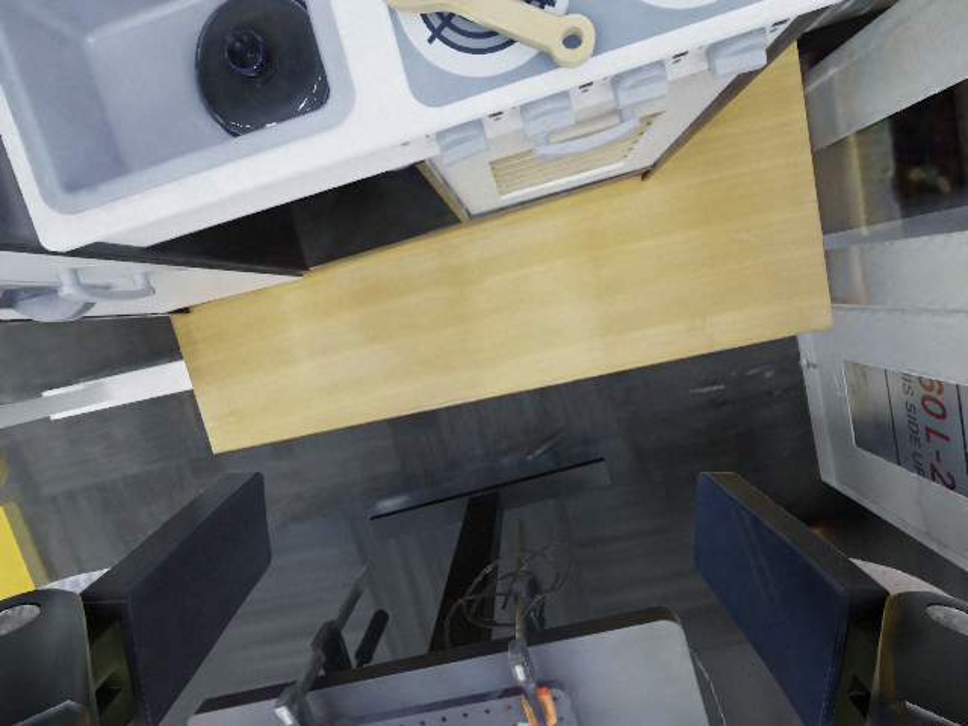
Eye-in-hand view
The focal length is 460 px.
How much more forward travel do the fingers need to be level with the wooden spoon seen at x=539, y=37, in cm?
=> 22.5
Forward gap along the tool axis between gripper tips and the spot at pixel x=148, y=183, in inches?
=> 10.0
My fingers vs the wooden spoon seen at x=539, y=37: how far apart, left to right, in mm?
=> right by 35
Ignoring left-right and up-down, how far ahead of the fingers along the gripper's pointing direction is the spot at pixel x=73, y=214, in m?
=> 0.261
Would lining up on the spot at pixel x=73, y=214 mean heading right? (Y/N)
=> N.
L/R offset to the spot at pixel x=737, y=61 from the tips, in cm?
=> right by 18.7
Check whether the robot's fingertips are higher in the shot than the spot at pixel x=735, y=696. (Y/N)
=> Y.
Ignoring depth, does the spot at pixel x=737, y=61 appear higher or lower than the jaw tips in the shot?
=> Higher.
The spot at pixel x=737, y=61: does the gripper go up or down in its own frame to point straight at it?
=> up
